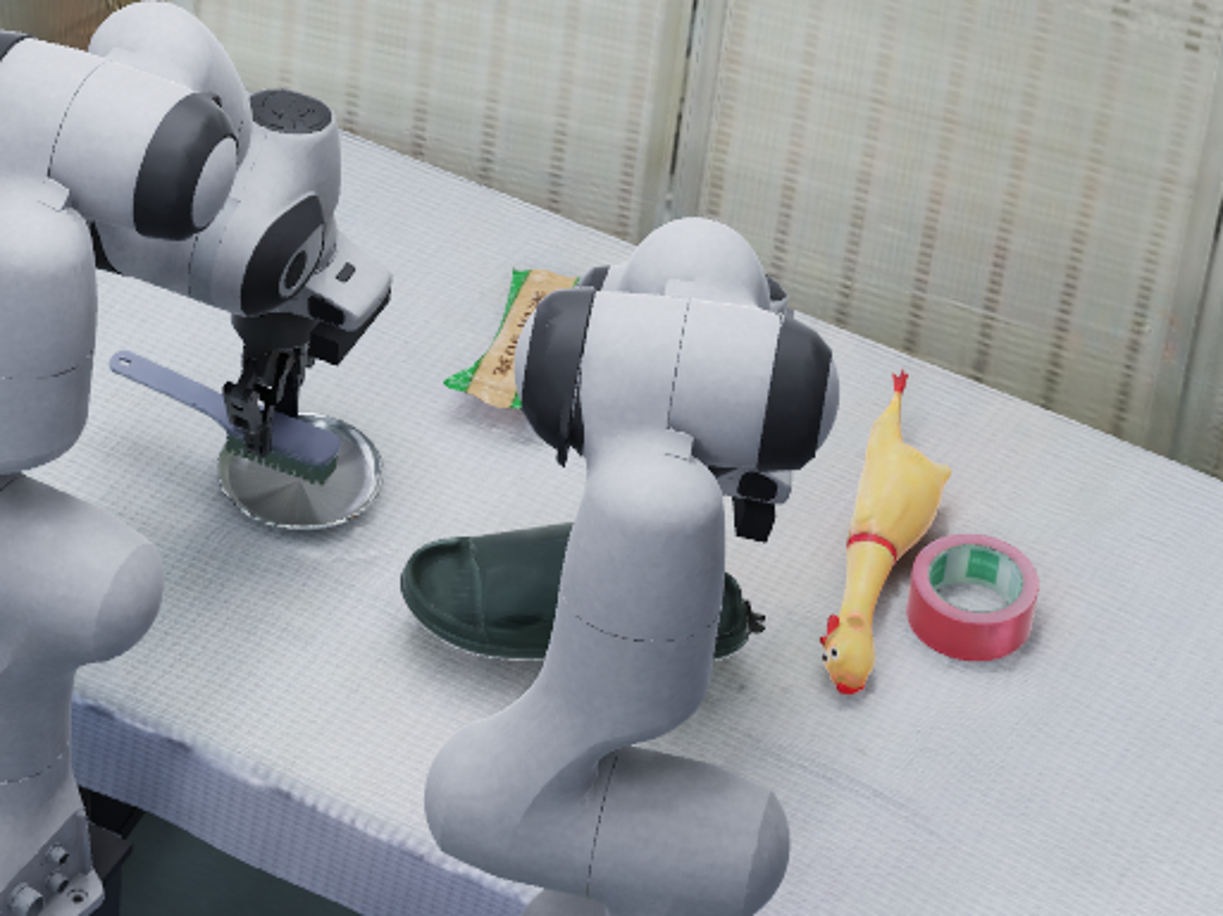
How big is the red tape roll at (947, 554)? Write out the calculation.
Real span ≈ 10.2 cm
Opposite edges: (908, 586), (1034, 607)
Span in pixels = √((1034 − 908)² + (607 − 586)²) = 128 px
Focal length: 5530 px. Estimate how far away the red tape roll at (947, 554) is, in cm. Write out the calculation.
Depth = focal length × real span ÷ span in pixels = 5530 × 10.2 ÷ 128 = 440.7 cm
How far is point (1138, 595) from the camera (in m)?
4.513
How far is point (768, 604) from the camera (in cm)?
448.2
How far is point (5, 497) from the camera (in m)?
3.965
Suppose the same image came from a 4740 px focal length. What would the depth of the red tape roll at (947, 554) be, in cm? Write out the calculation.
Depth = focal length × real span ÷ span in pixels = 4740 × 10.2 ÷ 128 = 377.7 cm
